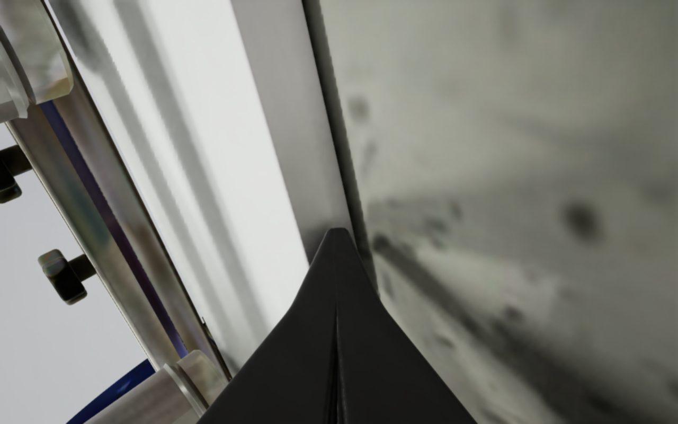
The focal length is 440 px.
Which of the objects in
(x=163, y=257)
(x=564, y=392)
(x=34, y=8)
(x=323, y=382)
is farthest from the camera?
(x=163, y=257)

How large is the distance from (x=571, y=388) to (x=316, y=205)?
6.4cm

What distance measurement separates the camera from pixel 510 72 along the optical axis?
6.4cm

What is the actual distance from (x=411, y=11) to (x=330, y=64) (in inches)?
0.98

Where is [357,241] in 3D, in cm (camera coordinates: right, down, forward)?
(0.5, 0.8, 11.8)

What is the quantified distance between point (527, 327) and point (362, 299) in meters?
0.036

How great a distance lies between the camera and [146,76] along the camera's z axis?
0.411ft

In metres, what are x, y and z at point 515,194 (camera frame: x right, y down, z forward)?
(0.029, -0.003, 0.073)

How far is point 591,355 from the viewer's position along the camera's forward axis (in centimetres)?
7.8

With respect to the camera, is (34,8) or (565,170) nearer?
(565,170)

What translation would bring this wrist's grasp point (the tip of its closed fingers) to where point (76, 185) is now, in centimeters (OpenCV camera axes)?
(-15.6, -2.4, 15.5)

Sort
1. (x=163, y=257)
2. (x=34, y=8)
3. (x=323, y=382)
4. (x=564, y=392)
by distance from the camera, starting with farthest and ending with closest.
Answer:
(x=163, y=257) → (x=34, y=8) → (x=564, y=392) → (x=323, y=382)

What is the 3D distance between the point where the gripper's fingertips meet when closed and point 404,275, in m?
0.018

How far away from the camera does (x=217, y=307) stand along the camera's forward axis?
20.4cm

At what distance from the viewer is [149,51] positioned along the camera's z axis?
115 mm

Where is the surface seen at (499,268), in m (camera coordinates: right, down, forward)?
(0.031, 0.011, 0.084)

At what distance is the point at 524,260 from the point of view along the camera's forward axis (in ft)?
0.259

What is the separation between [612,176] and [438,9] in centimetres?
3.5

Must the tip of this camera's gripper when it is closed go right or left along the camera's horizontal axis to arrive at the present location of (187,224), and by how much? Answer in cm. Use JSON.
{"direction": "left", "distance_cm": 5.9}

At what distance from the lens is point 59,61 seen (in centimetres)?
14.0

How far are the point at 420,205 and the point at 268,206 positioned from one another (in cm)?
3.7

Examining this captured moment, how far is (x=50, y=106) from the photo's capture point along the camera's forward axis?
9.94 inches

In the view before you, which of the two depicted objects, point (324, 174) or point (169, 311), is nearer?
point (324, 174)

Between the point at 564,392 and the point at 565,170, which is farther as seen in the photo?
the point at 564,392

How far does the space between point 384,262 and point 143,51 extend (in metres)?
0.084

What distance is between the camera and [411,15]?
0.071 metres

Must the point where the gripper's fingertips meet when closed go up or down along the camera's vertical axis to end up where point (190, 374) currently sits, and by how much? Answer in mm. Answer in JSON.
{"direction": "down", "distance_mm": 75}
